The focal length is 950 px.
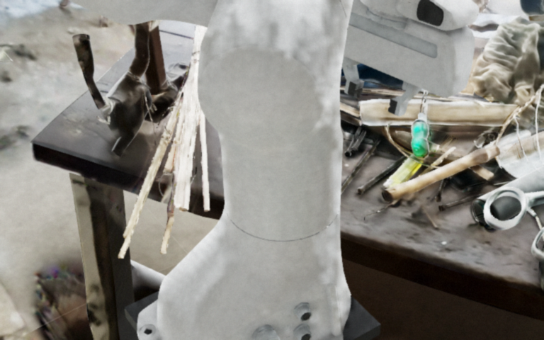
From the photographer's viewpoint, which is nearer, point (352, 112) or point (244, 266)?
point (244, 266)

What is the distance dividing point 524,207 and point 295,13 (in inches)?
18.58

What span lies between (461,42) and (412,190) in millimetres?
183

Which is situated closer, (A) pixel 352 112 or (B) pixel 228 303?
(B) pixel 228 303

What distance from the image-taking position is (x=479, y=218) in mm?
1101

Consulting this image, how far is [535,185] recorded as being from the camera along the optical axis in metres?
1.100

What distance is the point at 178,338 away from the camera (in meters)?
0.904

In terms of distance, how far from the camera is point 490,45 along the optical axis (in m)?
1.321

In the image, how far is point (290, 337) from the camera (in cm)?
92.0

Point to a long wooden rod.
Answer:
[457, 165]

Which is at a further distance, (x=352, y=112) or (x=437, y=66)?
(x=352, y=112)

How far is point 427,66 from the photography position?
41.05 inches

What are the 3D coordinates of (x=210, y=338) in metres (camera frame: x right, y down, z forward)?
(-0.057, 0.156, 0.878)

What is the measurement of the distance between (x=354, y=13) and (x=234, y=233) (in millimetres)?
337

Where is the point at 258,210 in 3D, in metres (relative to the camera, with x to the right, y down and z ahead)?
(-0.012, 0.036, 0.844)

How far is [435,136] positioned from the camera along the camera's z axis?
1.219 m

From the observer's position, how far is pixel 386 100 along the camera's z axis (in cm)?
123.1

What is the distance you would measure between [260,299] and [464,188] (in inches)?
14.37
